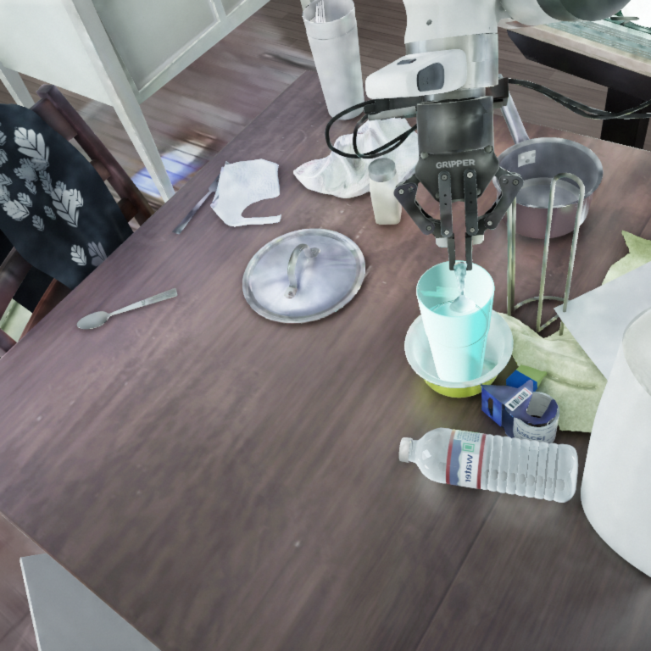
> What distance separates pixel <370, 420> from the camera?
A) 877 millimetres B) 409 millimetres
A)
> How far away does the metal pot lid near <306, 289> sit from the point where this was shot?
A) 233 millimetres B) 1022 millimetres C) 488 millimetres
B)
> At what distance from the camera does pixel <224, 403> appear?
A) 934 millimetres B) 487 millimetres C) 132 millimetres D) 254 millimetres
A)
> Which is at a greater distance from the camera, the white napkin near <245, 190> or the blue packaging near <515, 409>?
A) the white napkin B) the blue packaging
A)
> How far is it from the metal wire rack near <510, 225> over to the white napkin near <245, 190>?
A) 2907 millimetres B) 1669 millimetres C) 550 millimetres D) 959 millimetres
C)
